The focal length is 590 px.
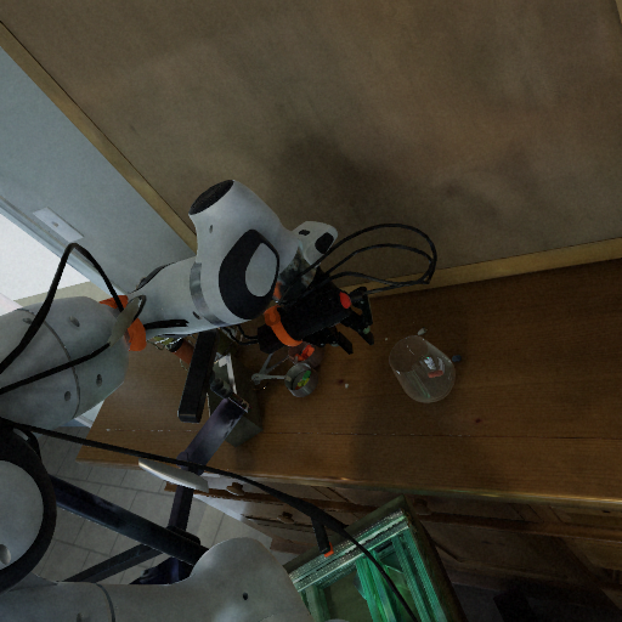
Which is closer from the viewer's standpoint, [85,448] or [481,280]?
[481,280]

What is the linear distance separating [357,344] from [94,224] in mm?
775

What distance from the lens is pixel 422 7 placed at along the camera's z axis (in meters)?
0.73

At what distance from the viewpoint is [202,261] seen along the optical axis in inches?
27.43

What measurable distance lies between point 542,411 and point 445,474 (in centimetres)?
17.1

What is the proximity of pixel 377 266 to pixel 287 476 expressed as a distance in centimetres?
42.5

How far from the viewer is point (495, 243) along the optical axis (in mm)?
992

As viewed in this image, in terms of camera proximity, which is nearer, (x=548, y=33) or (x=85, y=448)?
(x=548, y=33)

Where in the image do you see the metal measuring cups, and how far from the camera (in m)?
(292,379), 1.192 m

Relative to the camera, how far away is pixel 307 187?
1.02m

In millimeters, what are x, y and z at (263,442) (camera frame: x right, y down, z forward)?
(-94, 257, 1150)

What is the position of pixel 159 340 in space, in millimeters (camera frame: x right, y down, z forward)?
(-321, 63, 1254)

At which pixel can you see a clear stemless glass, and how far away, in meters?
(414, 377), 0.906 meters

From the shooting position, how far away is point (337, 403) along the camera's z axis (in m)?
1.10

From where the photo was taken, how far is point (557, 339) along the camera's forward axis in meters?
0.92

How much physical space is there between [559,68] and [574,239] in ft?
0.97

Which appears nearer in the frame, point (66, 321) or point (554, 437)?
point (66, 321)

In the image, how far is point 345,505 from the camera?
1.29m

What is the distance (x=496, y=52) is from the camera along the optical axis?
743 millimetres
